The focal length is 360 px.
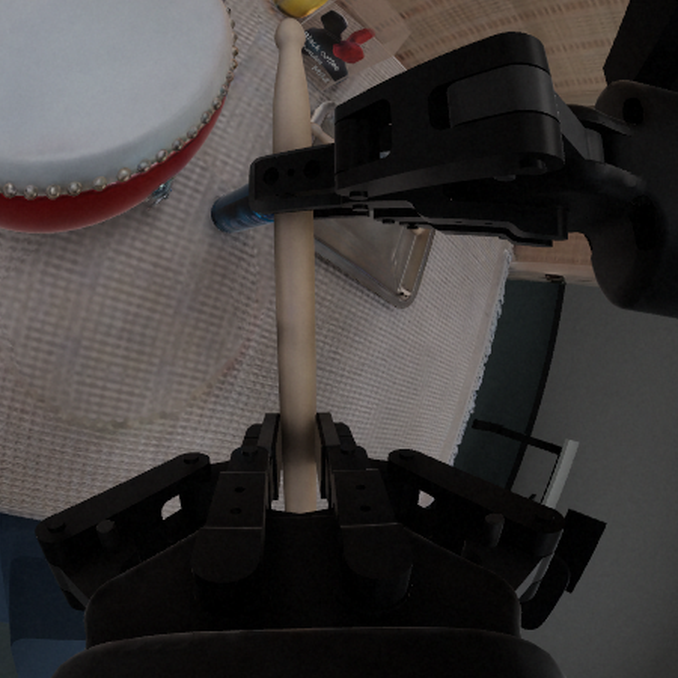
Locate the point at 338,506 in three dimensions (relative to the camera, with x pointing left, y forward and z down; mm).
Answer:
(0, 72, 36)

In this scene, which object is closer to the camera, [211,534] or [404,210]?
[211,534]

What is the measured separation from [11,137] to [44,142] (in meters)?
0.02

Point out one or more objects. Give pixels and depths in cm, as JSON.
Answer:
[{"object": "wooden drumstick", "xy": [287, 244], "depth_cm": 12.9}, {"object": "clear plastic box", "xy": [381, 30], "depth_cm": 26.9}, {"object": "red drum", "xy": [131, 73], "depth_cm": 13.7}]

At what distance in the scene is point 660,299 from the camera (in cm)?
7.2

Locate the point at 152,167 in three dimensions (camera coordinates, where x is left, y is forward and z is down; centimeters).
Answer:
(10.7, 17.5, -10.3)

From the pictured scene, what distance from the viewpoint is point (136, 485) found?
0.264 feet

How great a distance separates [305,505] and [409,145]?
0.14 metres

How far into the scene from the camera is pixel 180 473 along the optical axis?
3.54 inches

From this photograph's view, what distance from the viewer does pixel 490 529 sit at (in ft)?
0.23

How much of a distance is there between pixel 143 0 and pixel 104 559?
27.6cm

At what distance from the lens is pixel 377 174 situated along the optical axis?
73 millimetres

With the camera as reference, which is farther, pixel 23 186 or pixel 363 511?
pixel 23 186

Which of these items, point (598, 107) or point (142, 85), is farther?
point (142, 85)

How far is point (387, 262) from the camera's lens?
48.4 centimetres

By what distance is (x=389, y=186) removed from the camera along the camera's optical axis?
8.0cm

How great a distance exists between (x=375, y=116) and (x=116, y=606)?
11.9 cm

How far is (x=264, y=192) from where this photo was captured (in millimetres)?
113
